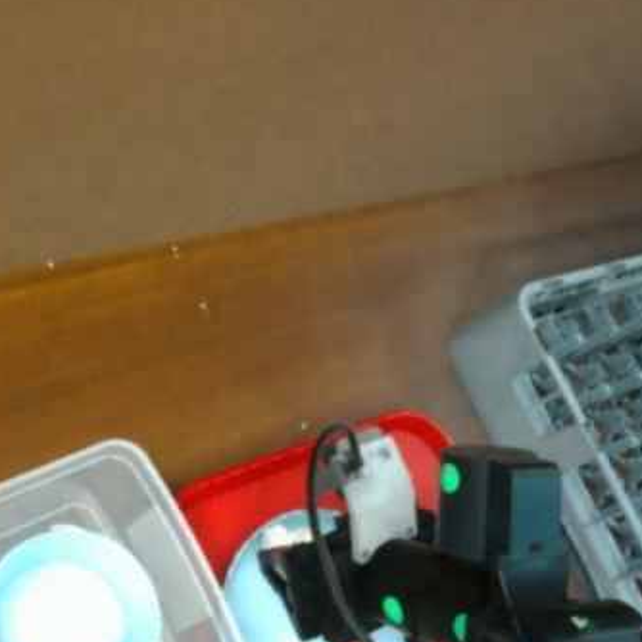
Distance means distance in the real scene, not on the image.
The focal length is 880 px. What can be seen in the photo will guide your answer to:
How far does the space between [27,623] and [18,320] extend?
0.242 metres

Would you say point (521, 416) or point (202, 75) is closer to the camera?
point (202, 75)

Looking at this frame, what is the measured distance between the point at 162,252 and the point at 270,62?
0.234 meters

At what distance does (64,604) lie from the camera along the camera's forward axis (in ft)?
1.913

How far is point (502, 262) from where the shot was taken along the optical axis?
3.231 feet

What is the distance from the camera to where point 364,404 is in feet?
2.655

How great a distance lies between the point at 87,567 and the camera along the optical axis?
597 mm

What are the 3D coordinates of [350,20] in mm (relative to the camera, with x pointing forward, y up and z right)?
(607, 201, 19)

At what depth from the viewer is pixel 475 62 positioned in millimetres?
749

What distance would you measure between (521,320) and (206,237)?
0.297 metres

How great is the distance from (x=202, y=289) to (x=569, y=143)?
498 millimetres

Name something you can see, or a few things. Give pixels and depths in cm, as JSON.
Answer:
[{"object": "light blue bowl", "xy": [93, 612], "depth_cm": 59.0}, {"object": "gray dishwasher rack", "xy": [489, 366], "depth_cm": 84.7}]

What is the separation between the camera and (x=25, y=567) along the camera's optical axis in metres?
0.576

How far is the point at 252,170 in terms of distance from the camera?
29.07 inches

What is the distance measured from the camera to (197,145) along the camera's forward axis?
66.0cm

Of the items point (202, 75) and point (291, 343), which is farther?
point (291, 343)

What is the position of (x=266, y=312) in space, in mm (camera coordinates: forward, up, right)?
(805, 8, -51)

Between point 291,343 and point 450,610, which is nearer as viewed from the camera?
point 450,610
